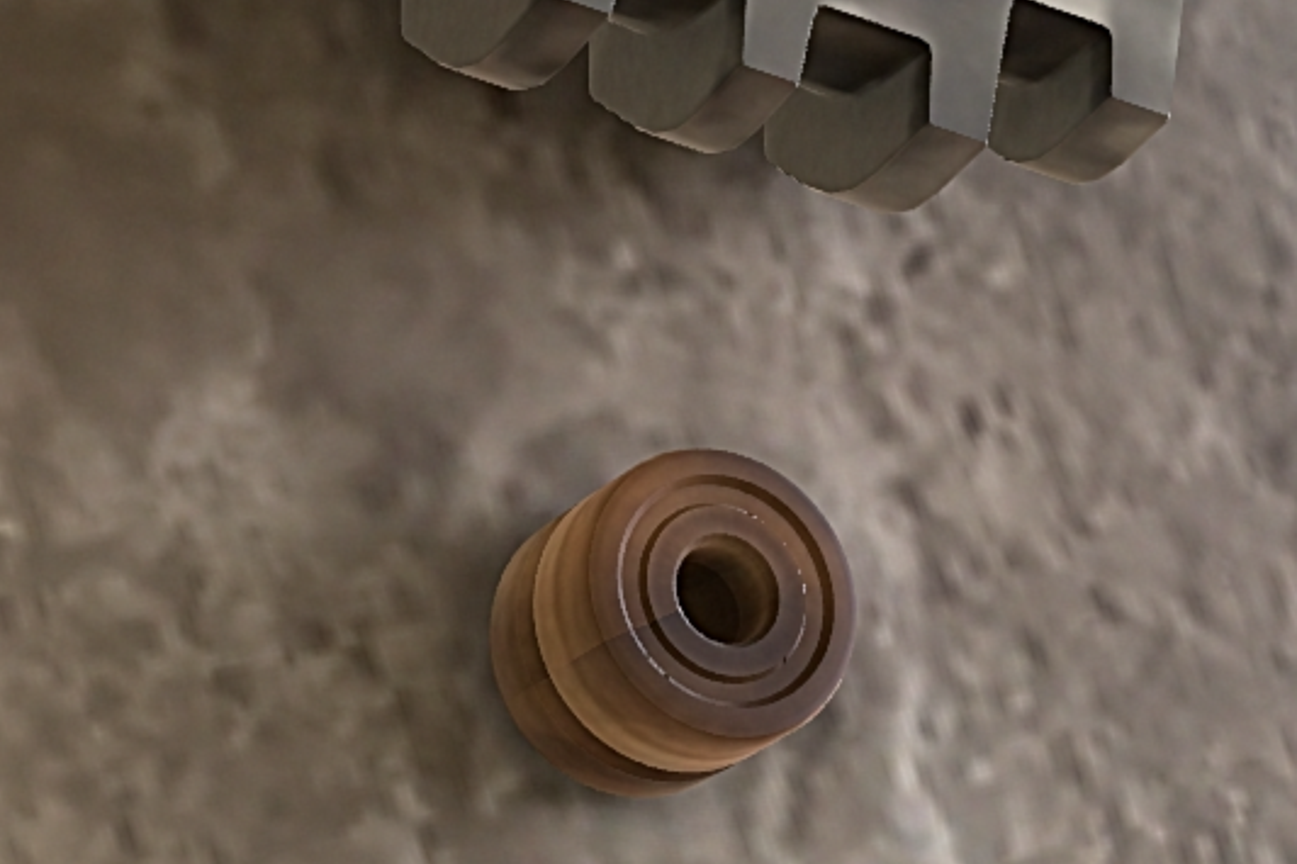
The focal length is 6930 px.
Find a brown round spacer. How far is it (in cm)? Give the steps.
Location: (680, 626)
Edge pixels: (517, 727), (828, 523)
Apparent size = √((828 − 517)² + (727 − 523)²) = 372 px
True size ≈ 4.1 cm
Distance from the camera = focal length × true size ÷ apparent size = 6930 × 4.1 ÷ 372 = 76.4 cm
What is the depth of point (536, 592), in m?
0.75
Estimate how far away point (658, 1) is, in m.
0.75
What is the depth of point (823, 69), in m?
0.76
